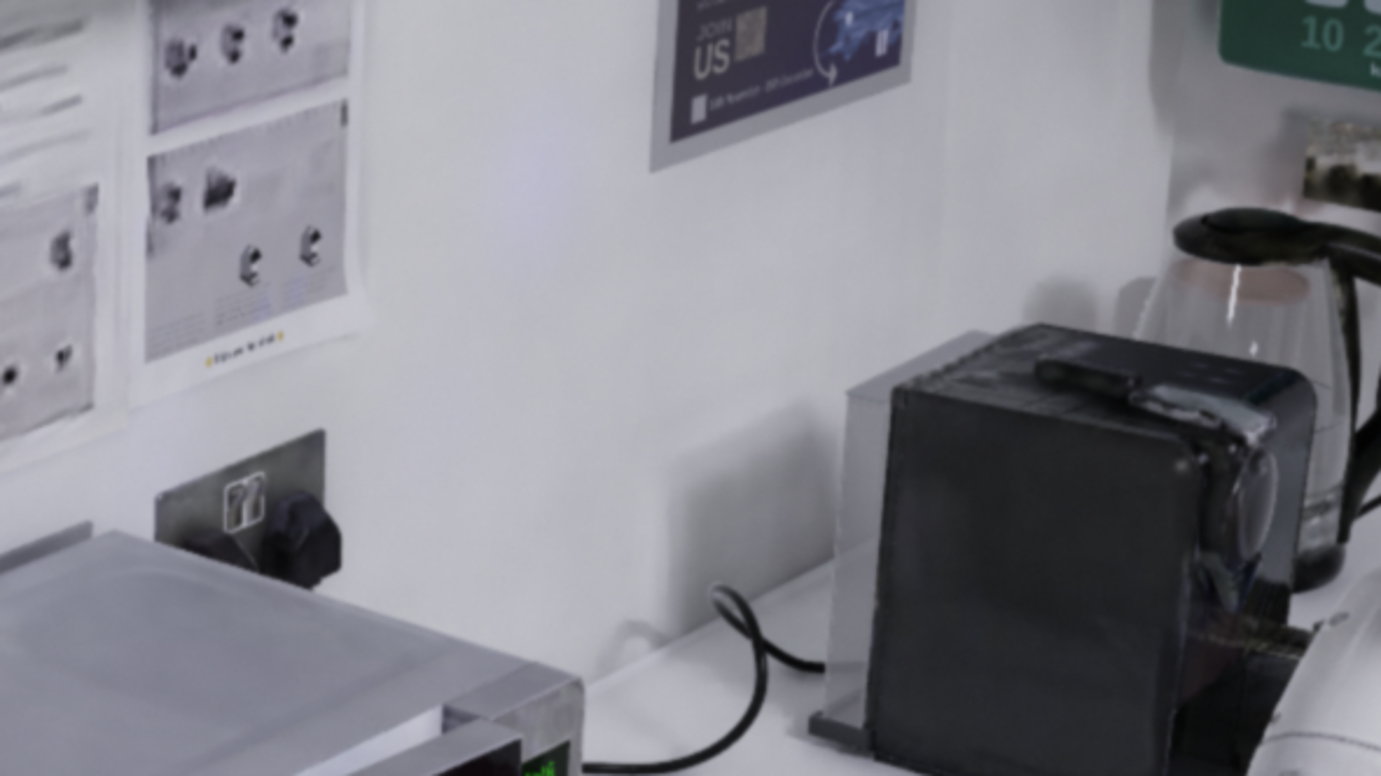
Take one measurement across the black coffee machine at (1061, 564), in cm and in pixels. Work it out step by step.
Actual size ≈ 25.6 cm
Opposite edges: (881, 519), (1287, 621)
Size in the image = √((1287 - 881)² + (621 - 519)²) = 419 px
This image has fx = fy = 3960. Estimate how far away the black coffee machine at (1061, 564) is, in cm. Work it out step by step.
Distance from the camera = focal length × actual size / size in the image = 3960 × 25.6 / 419 = 241.9 cm
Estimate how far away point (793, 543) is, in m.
2.656
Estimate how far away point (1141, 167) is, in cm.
296.2
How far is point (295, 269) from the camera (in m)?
2.134
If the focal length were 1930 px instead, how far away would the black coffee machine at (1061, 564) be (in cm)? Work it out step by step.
Distance from the camera = focal length × actual size / size in the image = 1930 × 25.6 / 419 = 117.9 cm
